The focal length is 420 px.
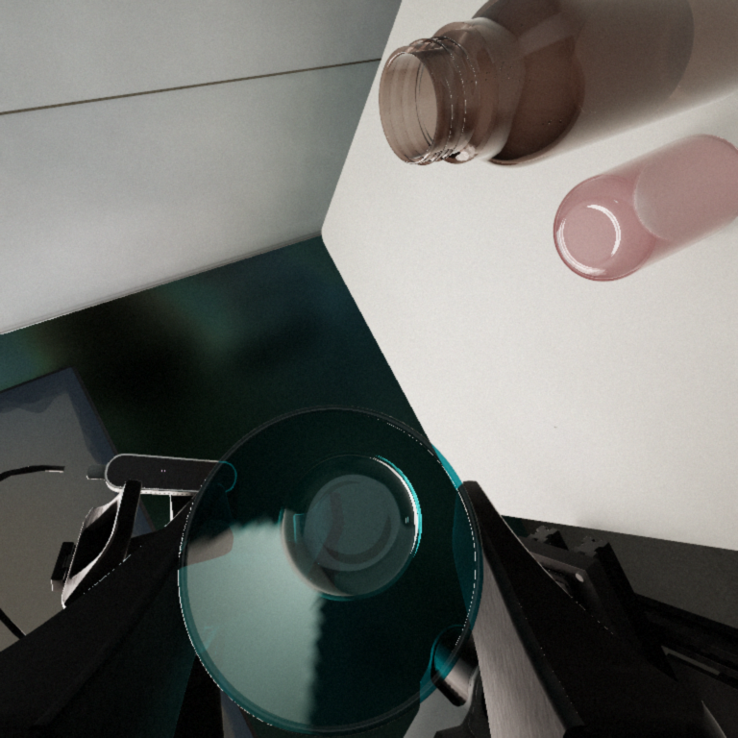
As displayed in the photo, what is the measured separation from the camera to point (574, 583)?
44.1 cm

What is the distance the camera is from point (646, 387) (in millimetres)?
369

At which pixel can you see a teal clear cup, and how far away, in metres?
[309, 619], 0.143 metres

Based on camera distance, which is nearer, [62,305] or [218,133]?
[218,133]

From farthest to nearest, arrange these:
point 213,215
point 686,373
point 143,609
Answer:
1. point 213,215
2. point 686,373
3. point 143,609

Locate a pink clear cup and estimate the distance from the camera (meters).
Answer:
(641, 214), 0.221 meters

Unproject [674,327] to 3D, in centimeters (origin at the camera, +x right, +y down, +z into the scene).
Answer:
(23.9, -3.3, 32.8)

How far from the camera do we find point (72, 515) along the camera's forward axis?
148.5 cm

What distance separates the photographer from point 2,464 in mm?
1445

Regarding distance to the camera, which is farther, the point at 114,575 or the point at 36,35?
the point at 36,35

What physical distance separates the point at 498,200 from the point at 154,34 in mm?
428

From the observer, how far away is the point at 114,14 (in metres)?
0.437

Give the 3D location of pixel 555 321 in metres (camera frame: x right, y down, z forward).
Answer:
(0.189, -0.048, 0.423)

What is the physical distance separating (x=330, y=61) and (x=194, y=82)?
20.0cm

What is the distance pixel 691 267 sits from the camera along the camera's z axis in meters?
0.300

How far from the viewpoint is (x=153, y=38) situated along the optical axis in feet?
1.555

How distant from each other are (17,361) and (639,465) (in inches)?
73.96

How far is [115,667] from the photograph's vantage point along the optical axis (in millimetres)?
73

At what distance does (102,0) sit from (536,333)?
56.0 centimetres
